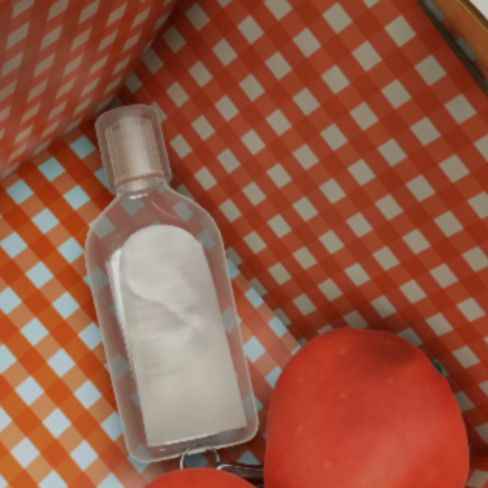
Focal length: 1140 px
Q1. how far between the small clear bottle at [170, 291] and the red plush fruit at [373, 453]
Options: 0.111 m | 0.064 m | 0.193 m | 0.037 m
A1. 0.064 m

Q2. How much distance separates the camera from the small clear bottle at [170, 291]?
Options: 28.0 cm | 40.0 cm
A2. 28.0 cm

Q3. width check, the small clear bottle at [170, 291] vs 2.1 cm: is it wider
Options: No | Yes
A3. Yes

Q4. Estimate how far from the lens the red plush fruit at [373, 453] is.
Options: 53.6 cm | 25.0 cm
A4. 25.0 cm

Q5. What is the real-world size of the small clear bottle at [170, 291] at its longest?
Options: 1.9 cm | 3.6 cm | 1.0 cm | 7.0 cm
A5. 7.0 cm

